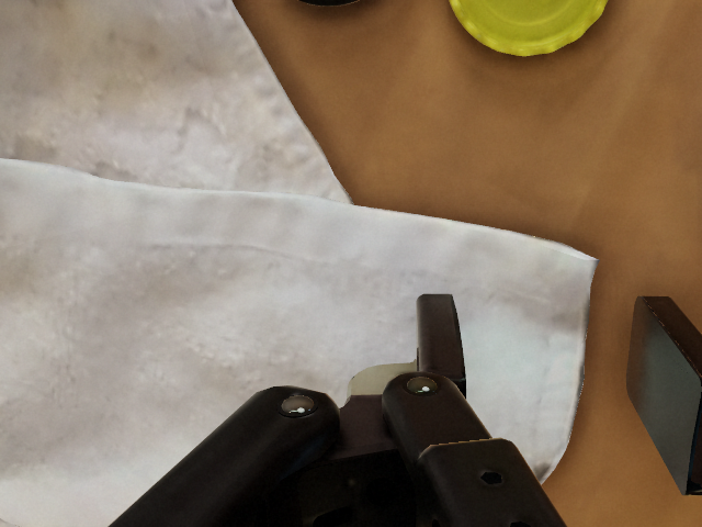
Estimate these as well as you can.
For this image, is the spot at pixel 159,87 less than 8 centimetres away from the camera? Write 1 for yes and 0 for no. 0
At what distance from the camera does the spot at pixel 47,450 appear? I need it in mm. Somewhere near 199 millimetres.
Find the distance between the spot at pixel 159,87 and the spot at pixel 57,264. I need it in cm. Straight line: 4.6 centimetres.
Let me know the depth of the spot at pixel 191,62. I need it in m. Approximately 0.165 metres.
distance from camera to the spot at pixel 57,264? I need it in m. Its depth is about 0.182 metres.
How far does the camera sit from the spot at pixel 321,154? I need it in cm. The camera is 17.1 centimetres from the spot at pixel 321,154.
